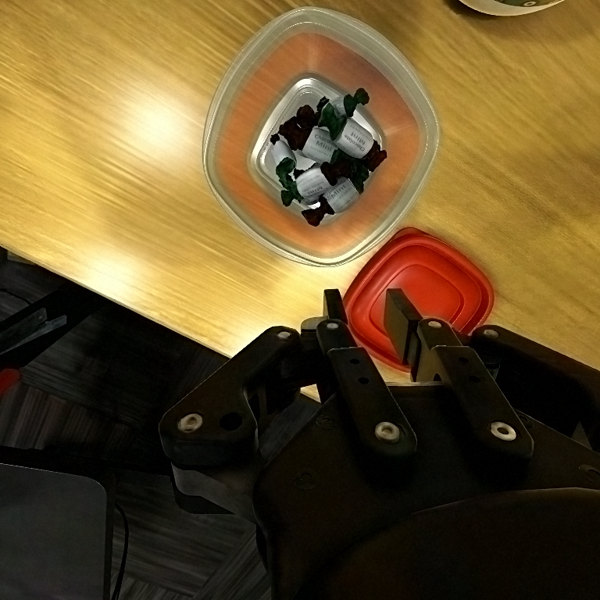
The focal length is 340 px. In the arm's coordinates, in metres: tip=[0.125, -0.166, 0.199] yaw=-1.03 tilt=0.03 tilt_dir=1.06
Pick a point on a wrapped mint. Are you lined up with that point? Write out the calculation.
Wrapped mint: at (306, 184)
Spot straight below the gripper: (338, 251)
Offset right in the image ≈ -0.026 m
Offset up in the image ≈ 0.053 m
Image right, in the arm's axes = (cos(yaw), sin(yaw)) = (cos(-1.03), sin(-1.03)) = (0.515, -0.857)
Image up, in the arm's axes = (-sin(yaw), cos(yaw)) = (0.857, 0.515)
Move = offset right × image right + offset up × image up = -0.026 × (0.515, -0.857) + 0.053 × (0.857, 0.515) = (0.032, 0.050) m
Target = tip + move = (0.125, -0.166) + (0.032, 0.050) = (0.157, -0.116) m
Length of the move = √(0.032² + 0.050²) = 0.059 m
Lined up (within 0.02 m)? 0.059 ≥ 0.02, so no
